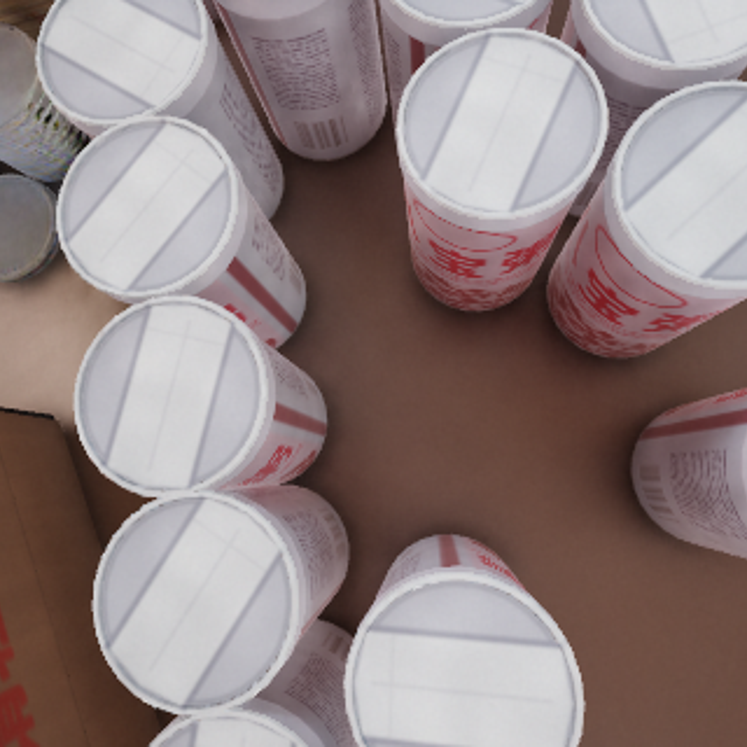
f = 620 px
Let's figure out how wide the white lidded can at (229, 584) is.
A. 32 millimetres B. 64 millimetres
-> B
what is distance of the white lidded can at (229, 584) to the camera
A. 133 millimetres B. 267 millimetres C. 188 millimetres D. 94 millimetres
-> C
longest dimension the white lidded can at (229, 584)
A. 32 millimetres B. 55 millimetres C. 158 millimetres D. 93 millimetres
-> D
